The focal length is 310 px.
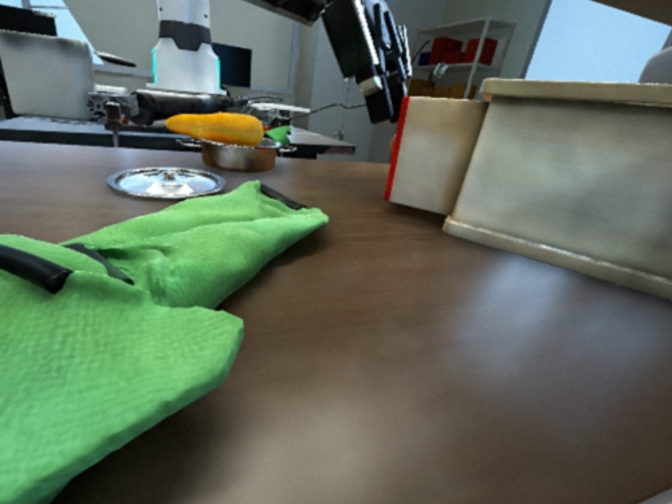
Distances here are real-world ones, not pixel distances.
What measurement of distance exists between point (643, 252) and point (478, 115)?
0.133 metres

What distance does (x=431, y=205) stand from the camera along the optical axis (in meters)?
0.276

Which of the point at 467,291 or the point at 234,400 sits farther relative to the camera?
the point at 467,291

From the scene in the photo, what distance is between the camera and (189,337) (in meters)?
0.079

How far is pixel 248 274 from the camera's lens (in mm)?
143

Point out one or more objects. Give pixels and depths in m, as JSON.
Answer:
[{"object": "plush carrot", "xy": [215, 125], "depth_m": 0.323}, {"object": "wooden box", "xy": [623, 169], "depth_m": 0.207}, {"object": "steel pot lid", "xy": [177, 182], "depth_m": 0.255}, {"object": "green cloth", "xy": [31, 369], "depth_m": 0.062}]

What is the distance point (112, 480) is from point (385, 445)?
2.75 inches

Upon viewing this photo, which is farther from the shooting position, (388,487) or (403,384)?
(403,384)

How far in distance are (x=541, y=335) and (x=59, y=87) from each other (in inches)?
28.21

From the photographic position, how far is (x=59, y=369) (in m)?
0.064

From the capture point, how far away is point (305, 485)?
7.9cm

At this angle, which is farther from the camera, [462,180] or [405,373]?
[462,180]

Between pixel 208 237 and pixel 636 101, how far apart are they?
243mm

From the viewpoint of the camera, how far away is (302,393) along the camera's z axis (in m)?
0.102

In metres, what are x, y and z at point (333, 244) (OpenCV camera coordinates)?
(-0.004, -0.006, 0.208)

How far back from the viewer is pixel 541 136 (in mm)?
217

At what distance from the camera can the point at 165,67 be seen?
2.094 feet

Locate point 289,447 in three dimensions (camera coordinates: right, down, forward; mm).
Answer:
(-14, 53, 86)
